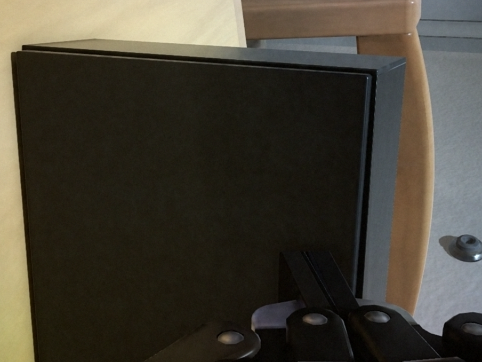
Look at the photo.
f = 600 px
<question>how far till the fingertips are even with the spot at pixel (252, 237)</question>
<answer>1.6 inches.</answer>
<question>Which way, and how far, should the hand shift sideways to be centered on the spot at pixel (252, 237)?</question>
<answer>Left 0.4 inches.</answer>
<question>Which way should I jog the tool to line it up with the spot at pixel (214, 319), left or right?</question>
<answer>Left.</answer>
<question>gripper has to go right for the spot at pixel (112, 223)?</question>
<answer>No.</answer>
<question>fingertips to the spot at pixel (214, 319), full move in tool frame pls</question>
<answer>Left 0.9 inches / down 1.4 inches / forward 1.9 inches.</answer>
